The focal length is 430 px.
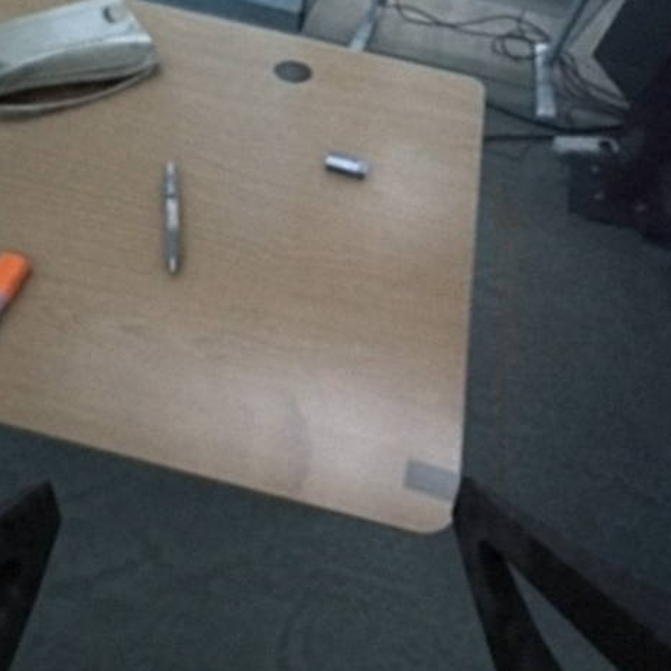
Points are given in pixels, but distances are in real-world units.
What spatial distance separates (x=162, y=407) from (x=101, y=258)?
6.31 inches

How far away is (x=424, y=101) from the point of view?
0.570 m

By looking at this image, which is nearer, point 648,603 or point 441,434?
point 648,603

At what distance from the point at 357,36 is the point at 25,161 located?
1.634 m

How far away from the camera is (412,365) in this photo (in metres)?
0.369

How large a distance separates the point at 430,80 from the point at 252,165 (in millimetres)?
297

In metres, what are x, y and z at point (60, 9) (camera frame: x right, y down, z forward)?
(-0.315, -0.371, 0.488)

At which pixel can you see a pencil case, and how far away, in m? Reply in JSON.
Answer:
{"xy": [114, 44], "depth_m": 0.476}

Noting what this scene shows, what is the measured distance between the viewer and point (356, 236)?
435 mm

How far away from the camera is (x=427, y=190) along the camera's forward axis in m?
0.485

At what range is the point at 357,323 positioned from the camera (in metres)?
0.383

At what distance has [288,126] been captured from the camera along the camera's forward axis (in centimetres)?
50.9

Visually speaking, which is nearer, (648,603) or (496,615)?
(648,603)

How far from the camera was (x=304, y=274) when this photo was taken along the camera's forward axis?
40.2 cm

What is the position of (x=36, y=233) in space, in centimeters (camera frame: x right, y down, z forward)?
(-27.6, -9.3, 38.3)

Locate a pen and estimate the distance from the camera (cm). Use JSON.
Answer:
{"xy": [172, 253], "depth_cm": 37.9}

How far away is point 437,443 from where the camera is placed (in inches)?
13.22

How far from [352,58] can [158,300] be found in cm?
45.1

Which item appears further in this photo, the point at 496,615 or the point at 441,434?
the point at 441,434
